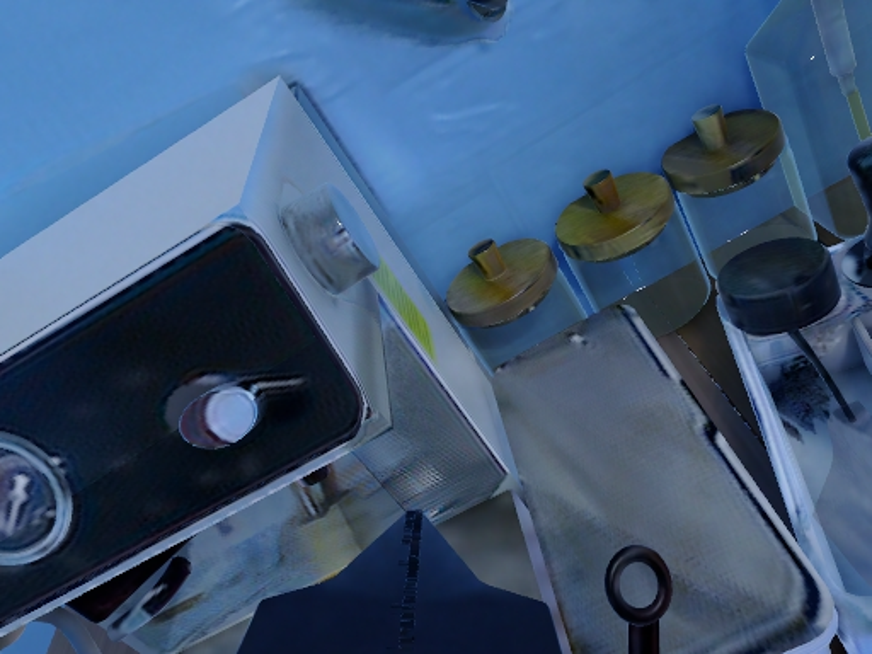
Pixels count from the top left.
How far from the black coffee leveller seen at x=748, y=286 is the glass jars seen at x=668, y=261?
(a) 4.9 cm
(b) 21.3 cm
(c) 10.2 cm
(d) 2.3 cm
c
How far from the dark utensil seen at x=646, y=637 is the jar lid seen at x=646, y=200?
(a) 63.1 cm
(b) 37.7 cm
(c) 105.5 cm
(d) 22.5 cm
b
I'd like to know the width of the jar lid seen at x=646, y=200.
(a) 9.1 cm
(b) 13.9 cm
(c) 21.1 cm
a
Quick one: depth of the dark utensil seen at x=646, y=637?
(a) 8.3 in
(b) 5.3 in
a
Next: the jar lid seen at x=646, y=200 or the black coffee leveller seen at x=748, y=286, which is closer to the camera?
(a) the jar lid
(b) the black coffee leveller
b
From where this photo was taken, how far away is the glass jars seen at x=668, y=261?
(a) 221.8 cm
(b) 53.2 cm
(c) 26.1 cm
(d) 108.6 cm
b
